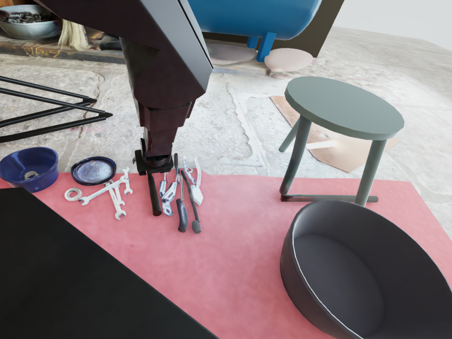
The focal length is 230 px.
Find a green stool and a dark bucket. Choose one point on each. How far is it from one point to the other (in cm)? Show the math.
Green stool: at (316, 97), depth ≈ 52.8 cm
Dark bucket: at (328, 243), depth ≈ 64.2 cm
Difference across the image ≈ 38.6 cm
Depth difference = 64.2 − 52.8 = 11.4 cm
Straight-line distance = √(difference across the image² + depth difference²) = √(38.6² + 11.4²) = 40.2 cm
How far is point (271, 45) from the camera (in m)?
1.446
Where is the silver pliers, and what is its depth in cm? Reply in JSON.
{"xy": [194, 190], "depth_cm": 70.0}
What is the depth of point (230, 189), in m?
0.743
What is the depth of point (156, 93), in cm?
27.3
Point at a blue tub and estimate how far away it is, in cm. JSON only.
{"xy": [25, 162], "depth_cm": 68.2}
